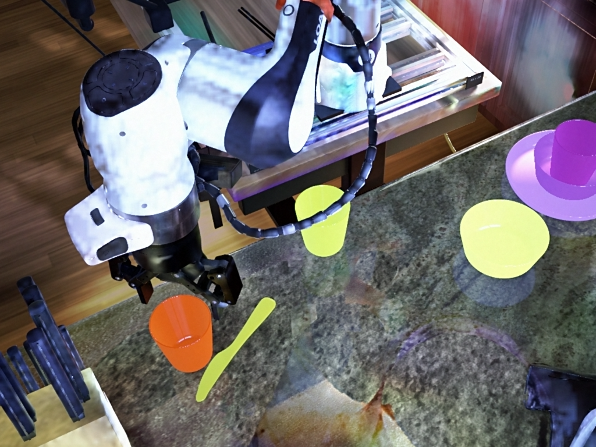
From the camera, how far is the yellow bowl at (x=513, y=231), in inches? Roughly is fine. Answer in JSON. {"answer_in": 41}
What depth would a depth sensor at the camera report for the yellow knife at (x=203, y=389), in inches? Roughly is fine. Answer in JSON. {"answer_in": 36}
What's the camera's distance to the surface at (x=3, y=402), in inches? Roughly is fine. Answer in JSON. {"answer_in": 25}
